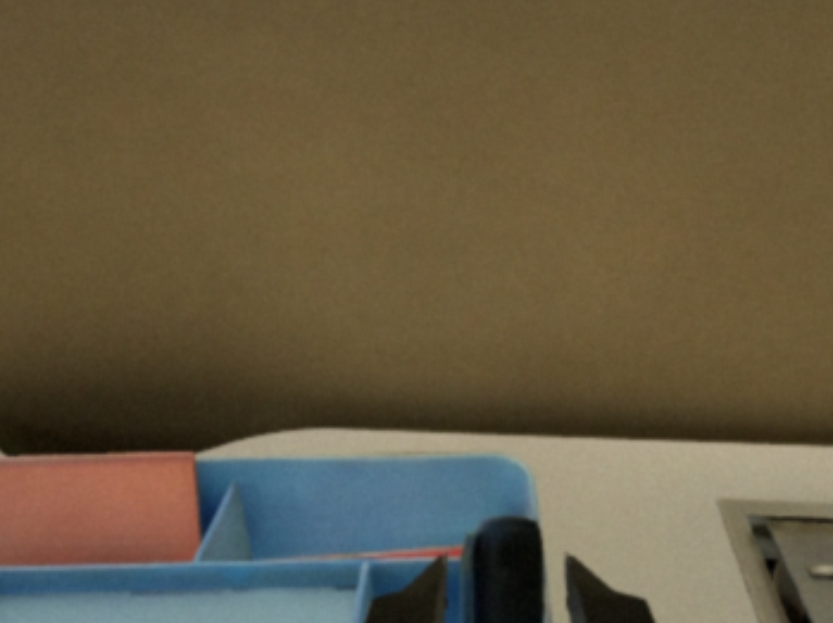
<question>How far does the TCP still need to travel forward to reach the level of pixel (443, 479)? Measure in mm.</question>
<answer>59</answer>
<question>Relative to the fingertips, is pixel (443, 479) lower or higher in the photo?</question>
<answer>higher</answer>
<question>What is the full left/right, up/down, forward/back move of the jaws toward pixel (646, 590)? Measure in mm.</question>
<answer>right: 64, down: 74, forward: 123</answer>
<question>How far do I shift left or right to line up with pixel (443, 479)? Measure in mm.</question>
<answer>left: 19</answer>
